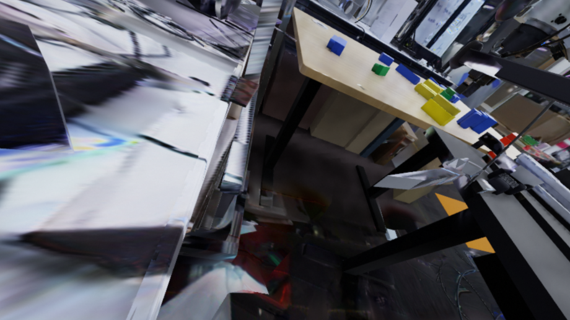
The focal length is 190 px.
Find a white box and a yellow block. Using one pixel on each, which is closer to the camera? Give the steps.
White box: pixel (391, 11), depth ≈ 111.4 cm
Yellow block: pixel (434, 108), depth ≈ 63.5 cm
Depths: 63.5 < 111.4
Closer to the camera: yellow block
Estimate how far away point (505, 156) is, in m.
0.402
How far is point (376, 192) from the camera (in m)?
1.460
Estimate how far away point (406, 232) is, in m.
1.476
